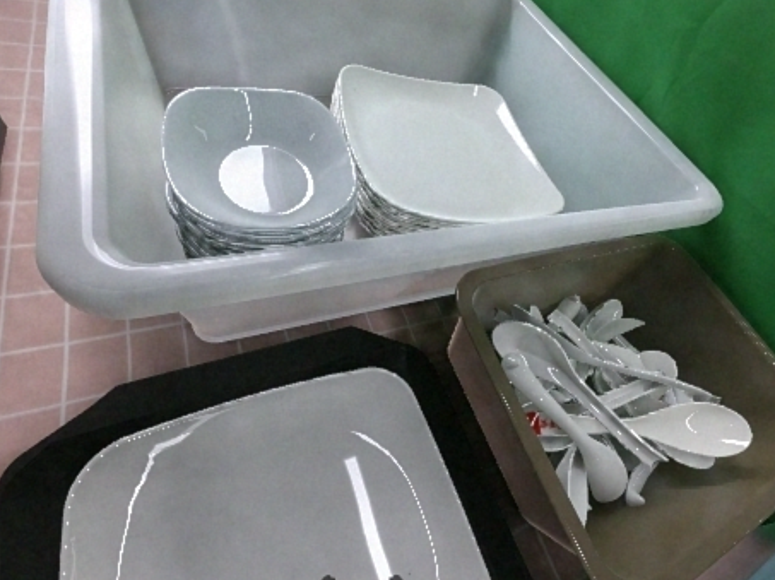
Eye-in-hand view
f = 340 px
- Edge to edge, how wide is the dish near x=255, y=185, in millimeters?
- 127 millimetres
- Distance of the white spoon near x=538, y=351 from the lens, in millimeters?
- 276 millimetres
